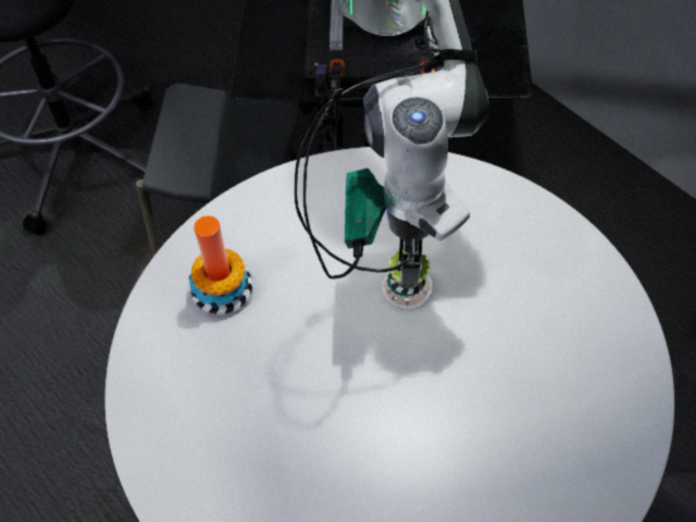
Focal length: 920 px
From the lens, the orange yellow ring at (222,285) is about 5 feet away.
From the lens, pixel (218,476) is about 5 feet away.
From the lens, the high stool at (36,17) is about 8 feet away.
